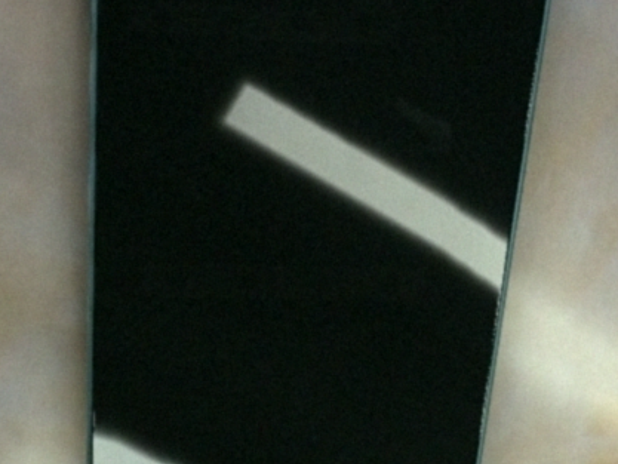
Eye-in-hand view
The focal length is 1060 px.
Distance of the surface at [549, 237] from the lens? Tell me briefly.
Maybe 7.5 in.
what depth is the surface at [203, 27] at
Tell me briefly.
Around 6.5 in.
Depth estimate for the surface at [506, 427], please. Tell me briefly.
7.9 in from the camera.
How far does the camera sit from the surface at [543, 193]? Tell me briefly.
7.4 in.
What's the depth of the surface at [535, 57] in this frame? Answer in a sentence.
I'd estimate 6.6 in.
